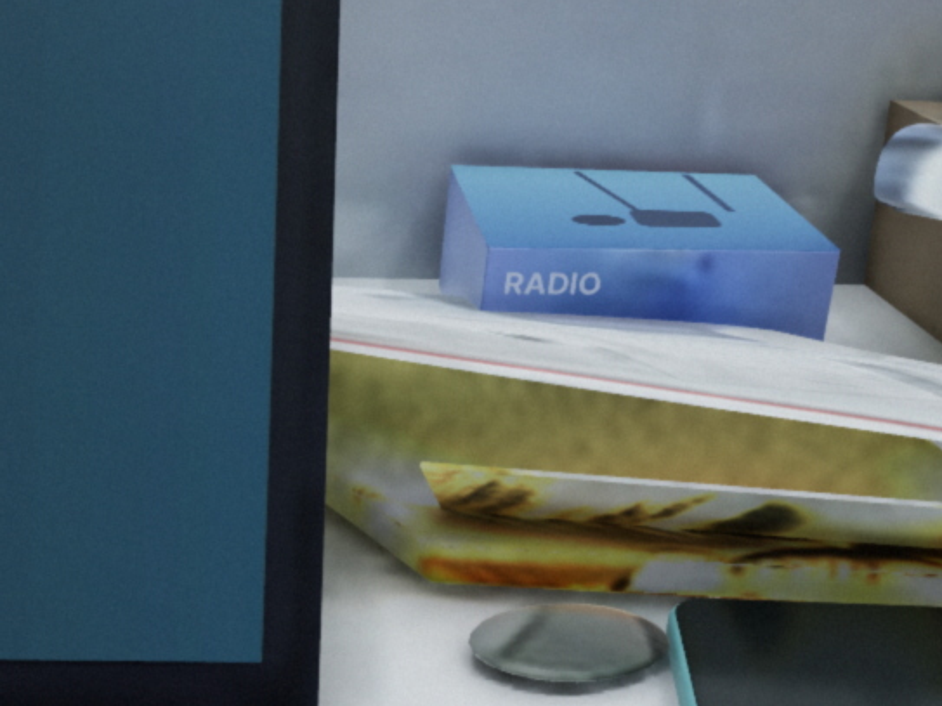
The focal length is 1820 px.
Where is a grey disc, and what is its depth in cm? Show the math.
Location: (540, 644)
Edge pixels: (468, 642), (669, 642)
Apparent size = 669 − 468 = 201 px
Physical size ≈ 4.8 cm
Distance = focal length × physical size ÷ apparent size = 1820 × 4.8 ÷ 201 = 43.5 cm
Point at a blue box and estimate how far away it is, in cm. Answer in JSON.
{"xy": [689, 233], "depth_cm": 64.6}
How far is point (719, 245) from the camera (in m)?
0.632
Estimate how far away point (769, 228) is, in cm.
66.3
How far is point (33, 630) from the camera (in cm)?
34.7
